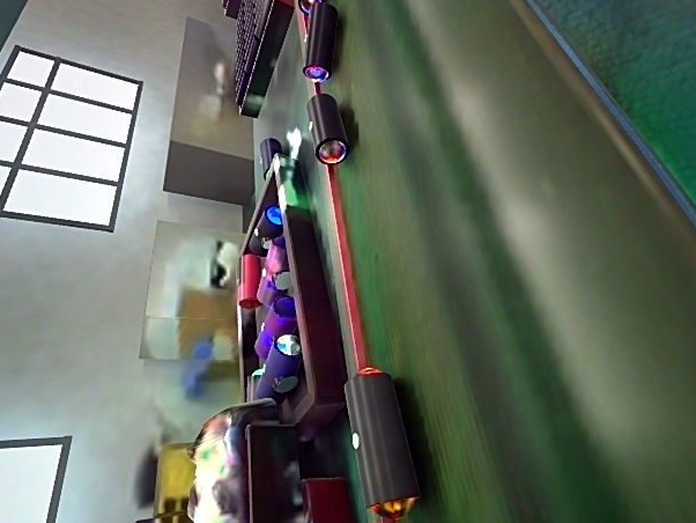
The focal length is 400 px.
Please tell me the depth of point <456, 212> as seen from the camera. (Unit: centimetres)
31.6
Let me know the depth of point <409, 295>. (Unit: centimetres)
35.8
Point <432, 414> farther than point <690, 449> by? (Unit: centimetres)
14.4
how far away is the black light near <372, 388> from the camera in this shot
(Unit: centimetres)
33.6
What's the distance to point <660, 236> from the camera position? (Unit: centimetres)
18.7
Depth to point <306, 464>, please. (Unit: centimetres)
50.7
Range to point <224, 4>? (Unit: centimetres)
127.8
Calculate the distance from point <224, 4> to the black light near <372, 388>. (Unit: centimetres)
138.4
